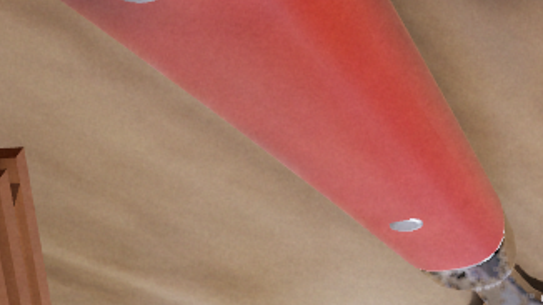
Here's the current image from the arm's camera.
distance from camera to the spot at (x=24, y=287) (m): 0.070
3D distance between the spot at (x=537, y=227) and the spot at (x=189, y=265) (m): 0.050
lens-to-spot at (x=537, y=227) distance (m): 0.127
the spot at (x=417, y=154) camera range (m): 0.078
